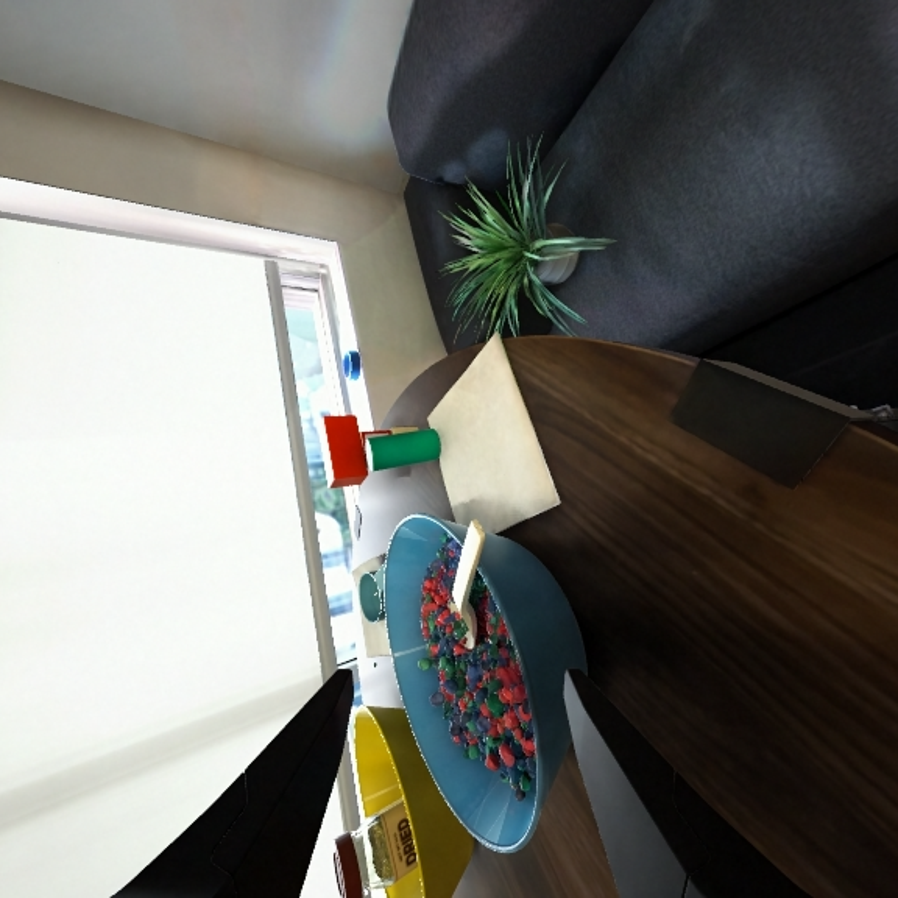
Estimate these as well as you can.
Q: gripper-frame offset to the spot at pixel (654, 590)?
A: right: 9.1 cm, down: 1.4 cm, forward: 6.4 cm
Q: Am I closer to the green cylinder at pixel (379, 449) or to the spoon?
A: spoon
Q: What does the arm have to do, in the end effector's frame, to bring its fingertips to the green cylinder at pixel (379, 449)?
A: left: 6.4 cm, up: 1.4 cm, forward: 21.3 cm
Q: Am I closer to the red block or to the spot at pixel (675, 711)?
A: spot at pixel (675, 711)
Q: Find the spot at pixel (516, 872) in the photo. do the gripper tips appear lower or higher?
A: higher
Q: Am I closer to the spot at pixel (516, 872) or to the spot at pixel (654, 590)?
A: spot at pixel (654, 590)
